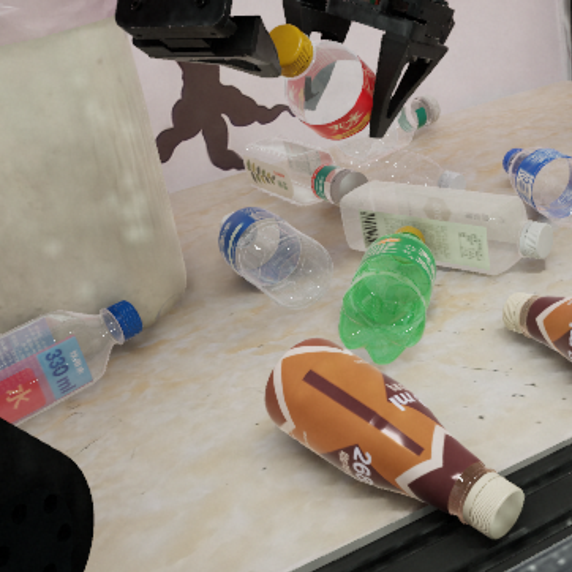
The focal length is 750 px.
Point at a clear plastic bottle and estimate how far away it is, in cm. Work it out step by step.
Location: (267, 245)
Endpoints: (254, 285), (296, 229)
Span in the image = sqrt((296 - 254)^2 + (285 - 229)^2) = 70 px
Actual span ≈ 5.8 cm
Depth = focal length * actual span / span in the image = 750 * 5.8 / 70 = 62.1 cm
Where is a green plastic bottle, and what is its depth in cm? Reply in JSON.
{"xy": [372, 312], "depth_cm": 50.8}
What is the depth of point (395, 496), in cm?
41.3
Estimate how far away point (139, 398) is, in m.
0.54
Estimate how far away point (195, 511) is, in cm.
42.9
